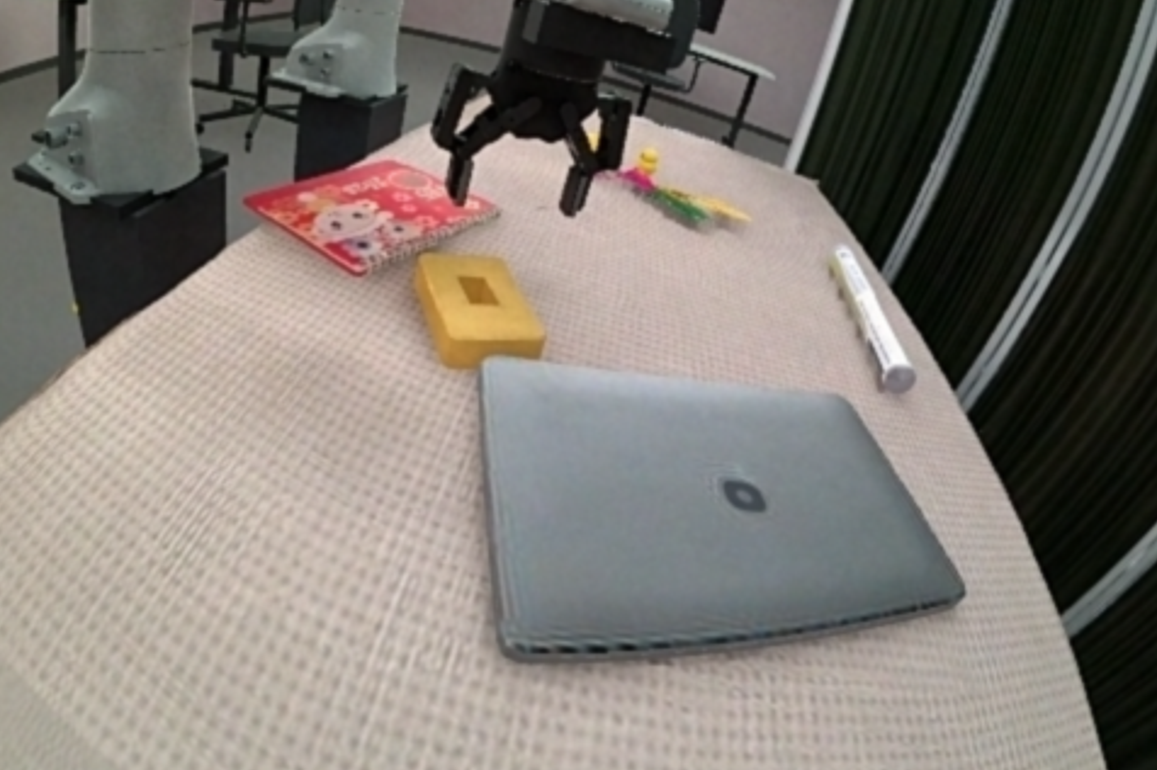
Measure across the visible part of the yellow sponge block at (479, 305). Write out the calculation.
Actual size: about 7.5 cm
Opposite edges: (425, 314), (524, 299)
Apparent size = sqrt((524 - 425)^2 + (314 - 299)^2) = 100 px
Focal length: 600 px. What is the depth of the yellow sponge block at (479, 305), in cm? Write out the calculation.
Distance from the camera = focal length * actual size / apparent size = 600 * 7.5 / 100 = 45.0 cm
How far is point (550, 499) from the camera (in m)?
0.31
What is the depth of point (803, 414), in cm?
43.5
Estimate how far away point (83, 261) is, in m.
0.51
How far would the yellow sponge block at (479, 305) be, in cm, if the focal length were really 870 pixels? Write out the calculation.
Distance from the camera = focal length * actual size / apparent size = 870 * 7.5 / 100 = 65.2 cm
